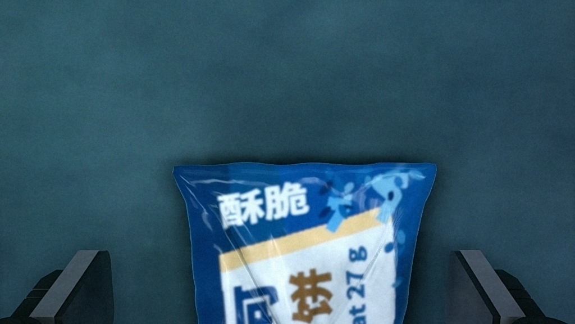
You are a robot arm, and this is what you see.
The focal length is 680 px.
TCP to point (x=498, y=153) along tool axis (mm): 13
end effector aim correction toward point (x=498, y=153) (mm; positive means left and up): -59, +30
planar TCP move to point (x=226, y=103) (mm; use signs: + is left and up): +14, +43
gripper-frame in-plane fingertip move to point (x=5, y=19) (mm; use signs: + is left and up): +70, +65
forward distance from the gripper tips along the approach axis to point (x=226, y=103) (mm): 13
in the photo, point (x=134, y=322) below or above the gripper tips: below
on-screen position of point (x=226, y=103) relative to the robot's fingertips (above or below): above
